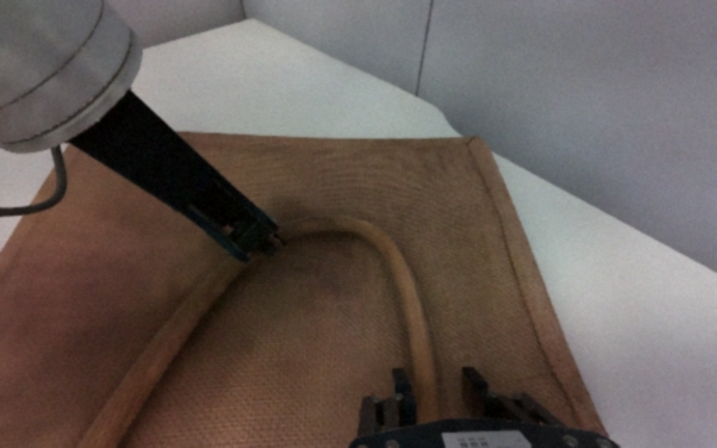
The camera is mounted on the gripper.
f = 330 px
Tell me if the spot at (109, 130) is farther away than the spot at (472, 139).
Nope

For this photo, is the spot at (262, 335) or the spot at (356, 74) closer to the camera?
Closer: the spot at (262, 335)

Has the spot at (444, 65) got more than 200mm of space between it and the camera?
Yep

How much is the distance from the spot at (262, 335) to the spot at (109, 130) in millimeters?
I'd say 137mm.

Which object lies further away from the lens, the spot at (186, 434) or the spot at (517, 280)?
It would be the spot at (517, 280).

